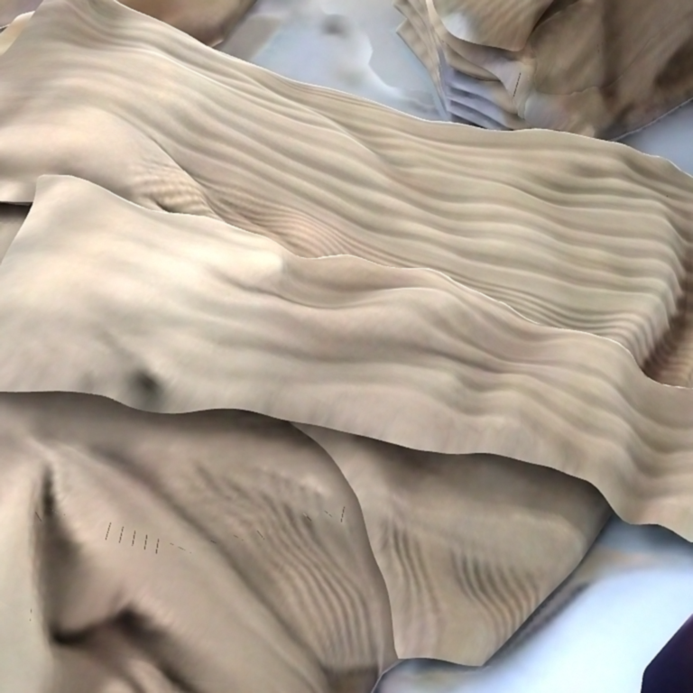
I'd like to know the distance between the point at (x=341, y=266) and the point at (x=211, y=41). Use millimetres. 290 millimeters
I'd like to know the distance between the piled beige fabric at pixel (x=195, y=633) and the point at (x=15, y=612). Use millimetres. 65 millimeters
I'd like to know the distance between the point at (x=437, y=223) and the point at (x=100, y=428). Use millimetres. 186 millimeters
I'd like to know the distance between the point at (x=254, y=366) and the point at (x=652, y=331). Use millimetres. 196 millimeters
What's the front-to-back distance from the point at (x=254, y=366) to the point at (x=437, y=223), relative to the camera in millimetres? 110 millimeters
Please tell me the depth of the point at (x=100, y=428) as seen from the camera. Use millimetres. 568 millimeters
